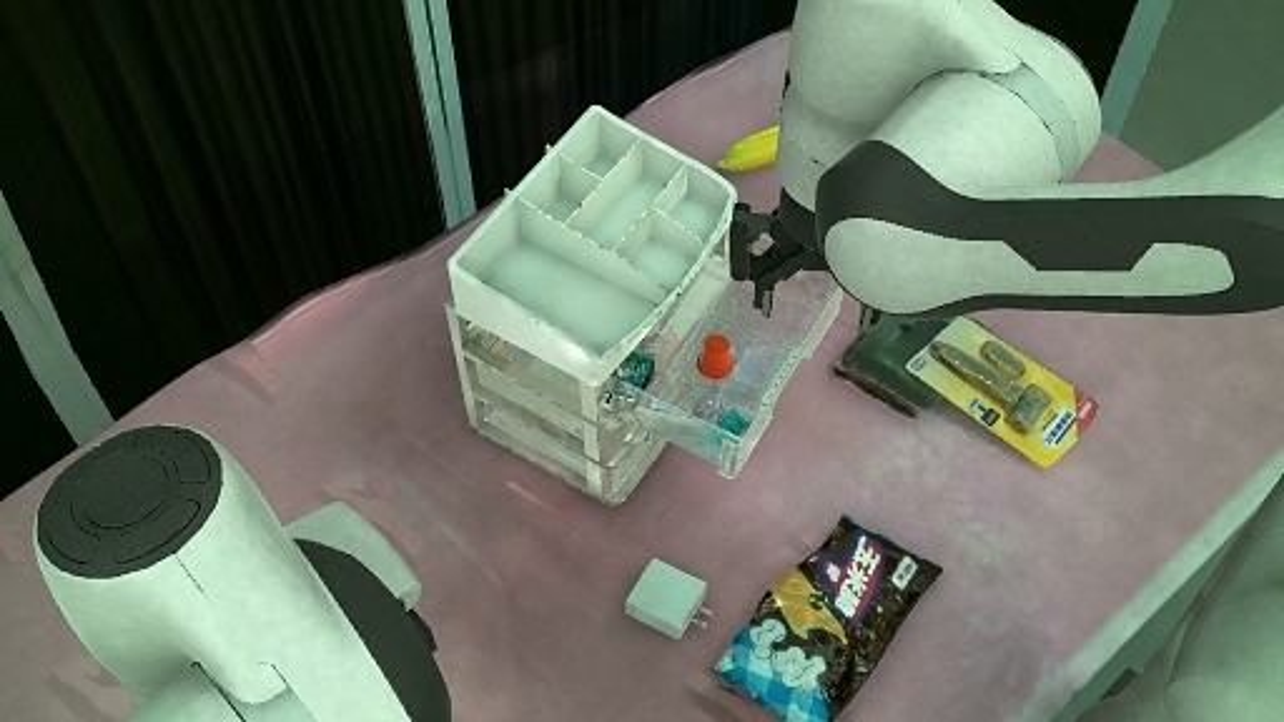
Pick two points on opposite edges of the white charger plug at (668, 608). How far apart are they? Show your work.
Actual size ≈ 5.1 cm
Opposite edges: (659, 628), (686, 574)
Size in pixels = √((686 − 659)² + (628 − 574)²) = 60 px
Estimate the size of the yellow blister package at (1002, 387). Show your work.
Actual size ≈ 16.1 cm
Opposite edges: (934, 338), (1077, 441)
Size in pixels = √((1077 − 934)² + (441 − 338)²) = 176 px
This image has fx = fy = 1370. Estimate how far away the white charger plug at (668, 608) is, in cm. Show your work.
Distance = focal length × actual size / size in pixels = 1370 × 5.1 / 60 = 116.4 cm
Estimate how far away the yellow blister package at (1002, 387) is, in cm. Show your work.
Distance = focal length × actual size / size in pixels = 1370 × 16.1 / 176 = 125.3 cm
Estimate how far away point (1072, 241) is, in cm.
62.5
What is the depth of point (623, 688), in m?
1.123
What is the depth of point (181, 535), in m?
0.486
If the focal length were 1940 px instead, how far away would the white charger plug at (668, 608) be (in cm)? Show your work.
Distance = focal length × actual size / size in pixels = 1940 × 5.1 / 60 = 164.9 cm
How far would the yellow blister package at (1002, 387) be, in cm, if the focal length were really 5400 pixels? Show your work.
Distance = focal length × actual size / size in pixels = 5400 × 16.1 / 176 = 494.0 cm
